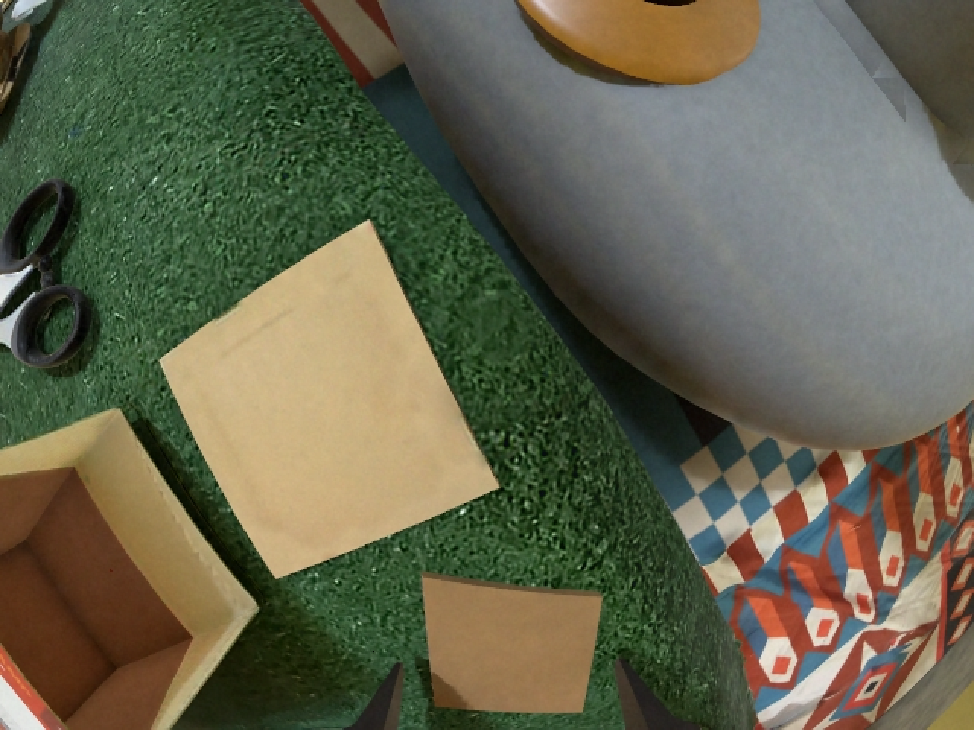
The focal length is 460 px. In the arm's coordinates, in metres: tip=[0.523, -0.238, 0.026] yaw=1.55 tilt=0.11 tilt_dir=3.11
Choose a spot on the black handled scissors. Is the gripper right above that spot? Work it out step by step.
Black handled scissors: pixel (17, 339)
Going straight down, the gripper lands at: (509, 655)
Gap right in the image: about -0.172 m
Gap up in the image: about 0.096 m
Image right, in the arm's axes = (cos(yaw), sin(yaw)) = (cos(1.55), sin(1.55)) = (0.021, 1.000)
Image up, in the arm's axes = (-sin(yaw), cos(yaw)) = (-1.000, 0.021)
Move = gap right * image right + gap up * image up = -0.172 * (0.021, 1.000) + 0.096 * (-1.000, 0.021) = (-0.100, -0.170) m
New position = tip + move = (0.523, -0.238) + (-0.100, -0.170) = (0.423, -0.408) m
Distance to move = sqrt((-0.100)^2 + (-0.170)^2) = 0.197 m
Lined up (within 0.02 m)? 0.197 >= 0.02, so no
